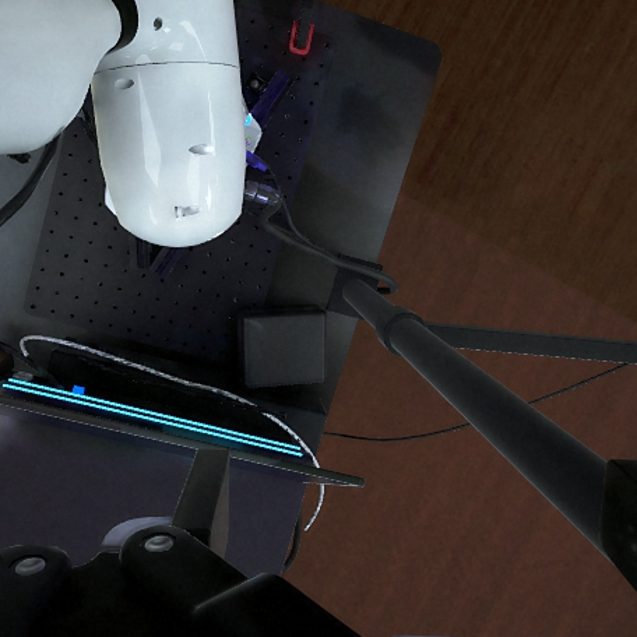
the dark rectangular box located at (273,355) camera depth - 0.886 m
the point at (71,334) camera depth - 0.905 m
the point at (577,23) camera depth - 1.721 m
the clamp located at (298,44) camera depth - 0.838 m
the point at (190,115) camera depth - 0.453 m
